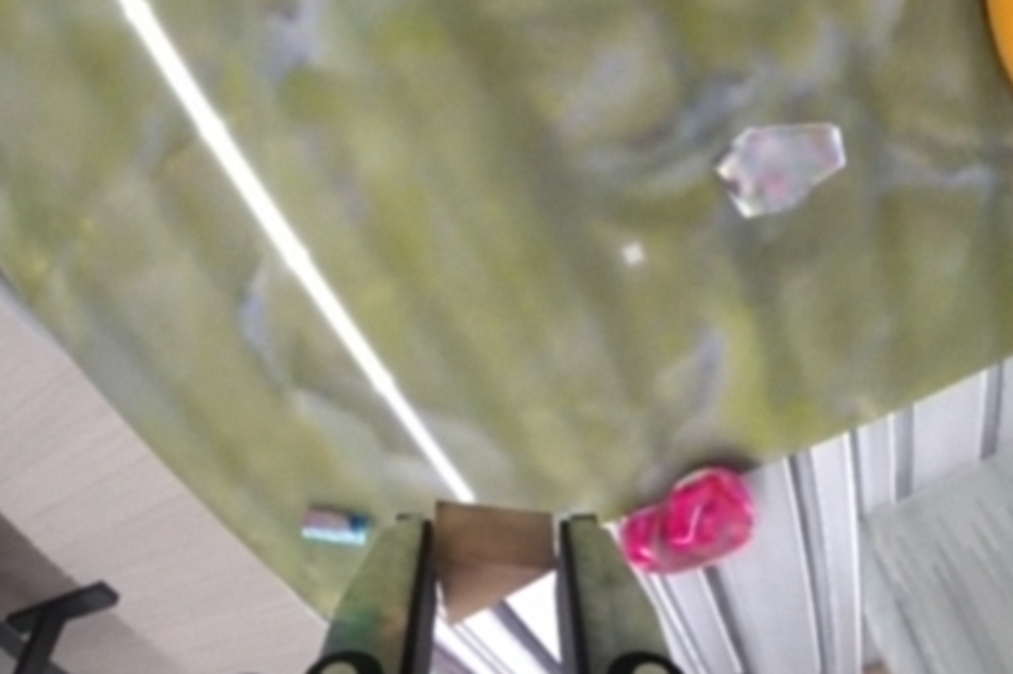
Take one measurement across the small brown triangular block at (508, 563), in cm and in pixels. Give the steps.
Physical size ≈ 2.1 cm
Endpoints: (433, 563), (557, 563)
Size in pixels = 557 − 433 = 124 px
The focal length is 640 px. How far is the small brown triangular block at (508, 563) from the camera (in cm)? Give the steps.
Depth = focal length × physical size / size in pixels = 640 × 2.1 / 124 = 10.8 cm
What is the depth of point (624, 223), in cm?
14.7
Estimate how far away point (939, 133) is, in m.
0.130
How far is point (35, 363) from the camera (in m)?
1.027
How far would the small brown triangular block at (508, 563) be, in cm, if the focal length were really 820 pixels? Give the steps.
Depth = focal length × physical size / size in pixels = 820 × 2.1 / 124 = 13.9 cm
